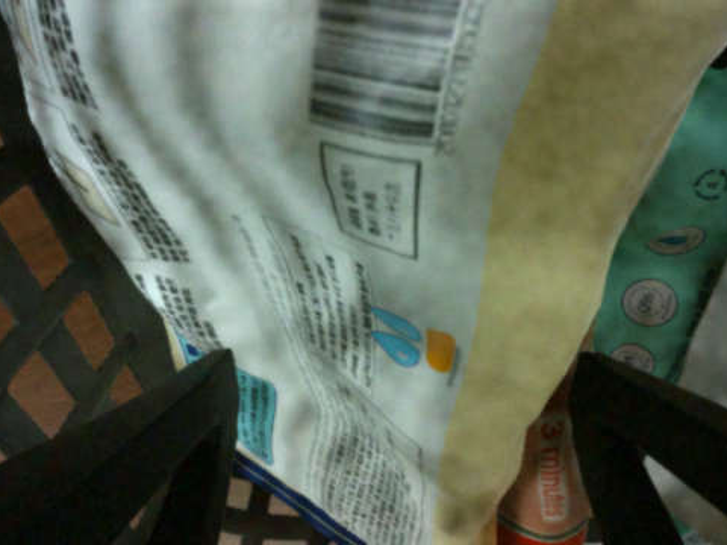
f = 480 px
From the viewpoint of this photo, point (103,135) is 0.08 m away.
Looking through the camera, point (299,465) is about 0.16 m away.
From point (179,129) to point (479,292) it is 0.05 m.
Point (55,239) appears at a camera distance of 0.19 m.
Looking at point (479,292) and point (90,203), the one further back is point (90,203).
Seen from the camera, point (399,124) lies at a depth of 0.05 m.
